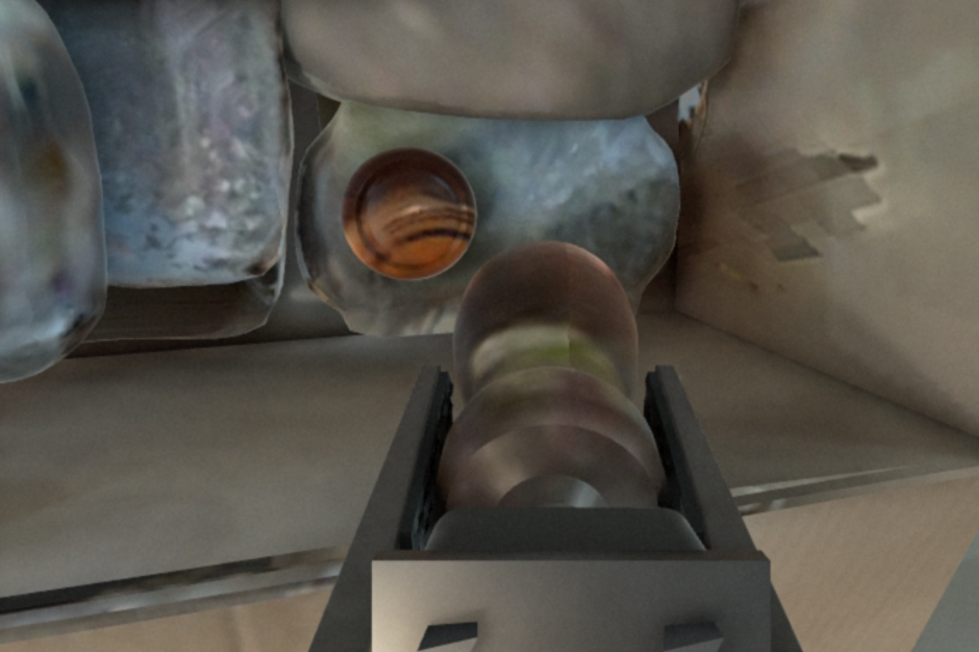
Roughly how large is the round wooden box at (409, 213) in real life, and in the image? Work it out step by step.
Actual size ≈ 6.7 cm
Edges: (340, 213), (477, 213)
Apparent size = 477 - 340 = 137 px
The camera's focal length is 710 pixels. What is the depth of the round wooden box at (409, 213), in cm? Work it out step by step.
Depth = focal length * actual size / apparent size = 710 * 6.7 / 137 = 34.7 cm
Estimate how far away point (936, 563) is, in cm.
30.7
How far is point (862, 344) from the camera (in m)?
0.345
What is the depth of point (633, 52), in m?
0.378
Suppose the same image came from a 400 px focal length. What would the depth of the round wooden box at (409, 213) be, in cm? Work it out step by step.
Depth = focal length * actual size / apparent size = 400 * 6.7 / 137 = 19.6 cm
